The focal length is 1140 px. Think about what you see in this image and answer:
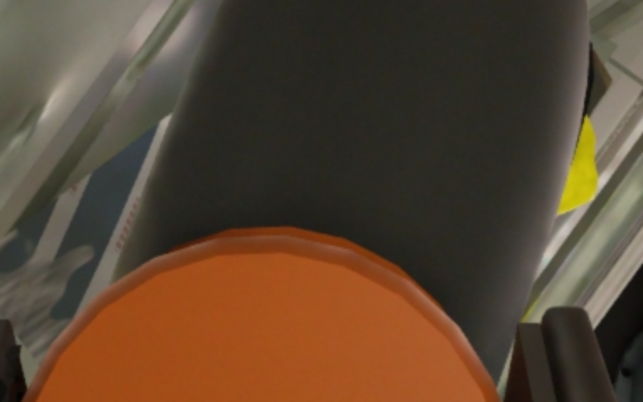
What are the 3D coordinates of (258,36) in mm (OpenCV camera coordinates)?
(-8, -21, 145)

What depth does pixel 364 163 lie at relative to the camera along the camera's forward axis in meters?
0.133

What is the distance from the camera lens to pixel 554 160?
0.150 metres

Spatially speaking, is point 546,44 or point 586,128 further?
point 586,128

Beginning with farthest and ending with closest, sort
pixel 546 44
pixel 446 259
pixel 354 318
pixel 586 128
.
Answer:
pixel 586 128 → pixel 546 44 → pixel 446 259 → pixel 354 318

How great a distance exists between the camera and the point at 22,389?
0.350 feet

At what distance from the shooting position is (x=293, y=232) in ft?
0.382

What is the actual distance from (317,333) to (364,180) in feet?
0.137

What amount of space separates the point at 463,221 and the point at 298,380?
0.047 m

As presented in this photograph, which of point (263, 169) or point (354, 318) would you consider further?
point (263, 169)

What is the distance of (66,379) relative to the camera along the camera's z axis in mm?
93

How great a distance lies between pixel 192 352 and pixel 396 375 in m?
0.017

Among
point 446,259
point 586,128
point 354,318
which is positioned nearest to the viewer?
point 354,318

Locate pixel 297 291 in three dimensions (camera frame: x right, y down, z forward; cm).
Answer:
(-0.2, 0.7, 9.3)

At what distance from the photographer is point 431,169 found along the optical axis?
0.135 meters

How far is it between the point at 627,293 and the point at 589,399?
1.230 metres

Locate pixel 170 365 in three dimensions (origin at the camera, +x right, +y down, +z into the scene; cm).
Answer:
(-1.2, 1.4, 9.3)

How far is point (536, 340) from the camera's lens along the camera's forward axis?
0.101 meters

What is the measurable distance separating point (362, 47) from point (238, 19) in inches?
0.78

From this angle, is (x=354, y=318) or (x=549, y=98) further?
(x=549, y=98)

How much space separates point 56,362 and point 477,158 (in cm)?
6.4

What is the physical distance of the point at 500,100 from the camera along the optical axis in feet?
0.469

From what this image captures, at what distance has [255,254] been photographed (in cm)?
9.3
